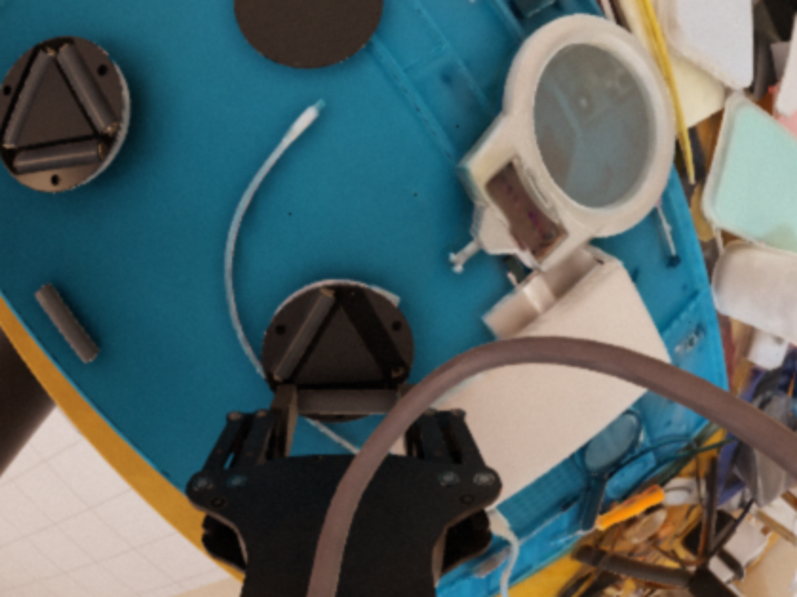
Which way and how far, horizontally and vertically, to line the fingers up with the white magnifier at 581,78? Right by 4.5 inches, up by 5.7 inches
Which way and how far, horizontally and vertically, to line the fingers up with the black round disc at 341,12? Left by 0.1 inches, up by 6.6 inches
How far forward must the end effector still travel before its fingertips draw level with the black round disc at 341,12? 1.2 inches
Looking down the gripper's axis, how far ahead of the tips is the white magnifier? 1.4 inches
